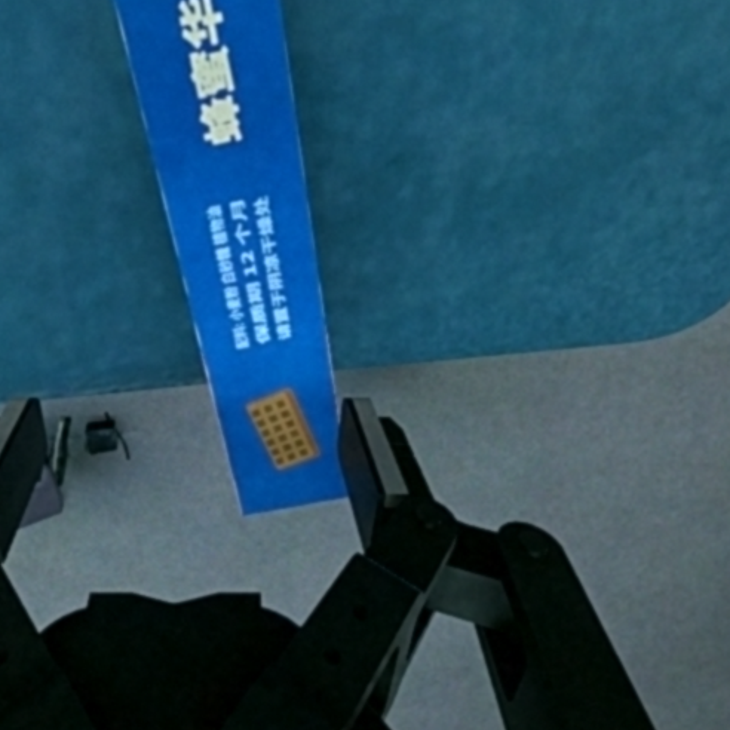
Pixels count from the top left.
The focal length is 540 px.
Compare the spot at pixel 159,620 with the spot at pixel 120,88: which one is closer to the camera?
Depth-wise, of the spot at pixel 159,620 and the spot at pixel 120,88, the nearer is the spot at pixel 159,620.
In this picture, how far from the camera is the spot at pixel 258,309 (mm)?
Relative to the camera, the spot at pixel 258,309 sits at a depth of 168 mm.
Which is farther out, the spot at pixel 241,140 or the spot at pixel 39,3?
Given the spot at pixel 241,140 and the spot at pixel 39,3, the farther one from the lens is the spot at pixel 39,3.
